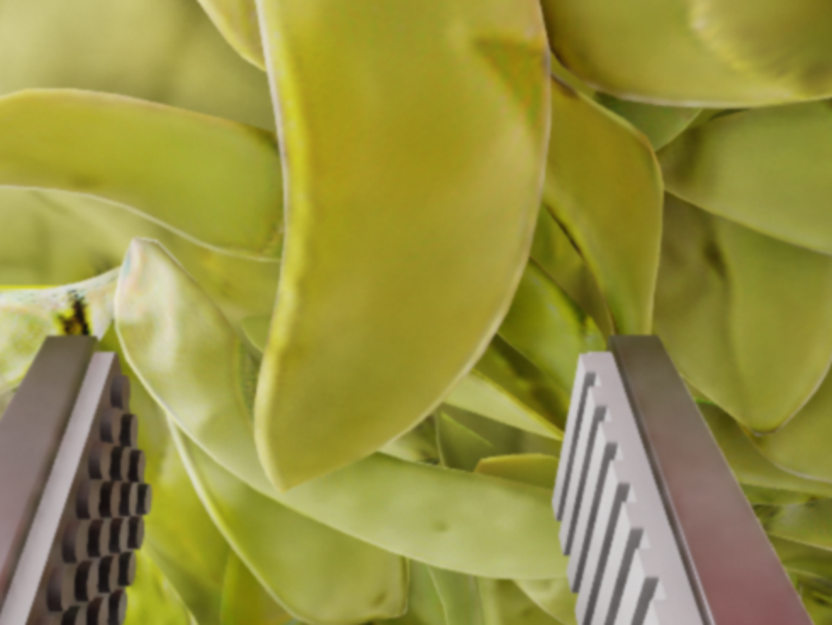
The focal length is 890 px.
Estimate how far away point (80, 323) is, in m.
0.122
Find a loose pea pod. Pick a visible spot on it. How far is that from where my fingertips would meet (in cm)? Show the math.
Where the fingertips would meet: pixel (353, 430), depth ≈ 8.9 cm
Loose pea pod: pixel (401, 51), depth ≈ 8.7 cm
Ahead = object depth − fingertip depth = 8.7 − 8.9 = -0.2 cm
Right of the fingertips ≈ 0.5 cm
Down from the fingertips ≈ -3.8 cm
Total distance = √(ahead² + right² + down²) = √((-0.2)² + 0.5² + (-3.8)²) = 3.8 cm
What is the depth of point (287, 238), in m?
0.097
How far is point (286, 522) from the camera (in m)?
0.147
